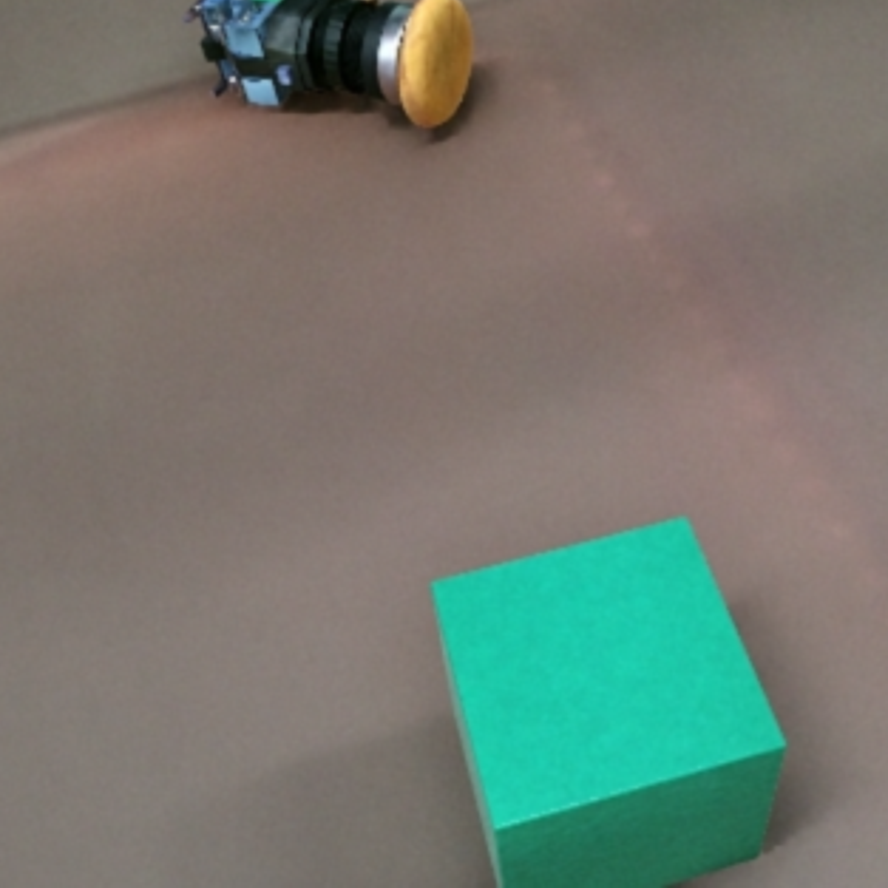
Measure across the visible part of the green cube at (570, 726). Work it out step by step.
Physical span ≈ 5.0 cm
Edge pixels: (465, 753), (757, 680)
Span in the image = √((757 - 465)² + (753 - 680)²) = 301 px
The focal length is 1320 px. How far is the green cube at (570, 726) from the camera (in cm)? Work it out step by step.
Depth = focal length × physical span / span in the image = 1320 × 5.0 / 301 = 21.9 cm
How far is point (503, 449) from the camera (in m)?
0.317
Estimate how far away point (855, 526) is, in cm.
30.0
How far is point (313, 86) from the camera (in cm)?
38.8
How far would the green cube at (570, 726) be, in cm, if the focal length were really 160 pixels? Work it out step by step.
Depth = focal length × physical span / span in the image = 160 × 5.0 / 301 = 2.7 cm
